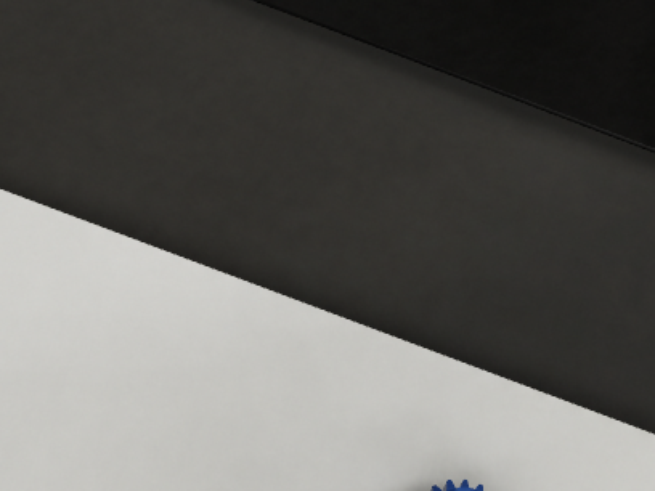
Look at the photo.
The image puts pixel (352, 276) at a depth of 230 millimetres.
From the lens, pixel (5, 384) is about 215 millimetres away.
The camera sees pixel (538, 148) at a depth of 245 millimetres.
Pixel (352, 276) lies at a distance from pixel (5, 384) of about 88 millimetres.
